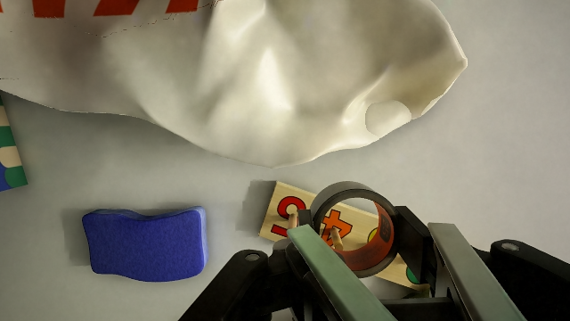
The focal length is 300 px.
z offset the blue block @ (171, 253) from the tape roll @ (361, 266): 13.4 centimeters.
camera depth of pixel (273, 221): 28.8 centimeters.
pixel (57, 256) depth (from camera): 31.6 centimeters.
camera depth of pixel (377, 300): 7.4 centimeters.
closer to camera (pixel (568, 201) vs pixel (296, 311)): Pixel (296, 311).
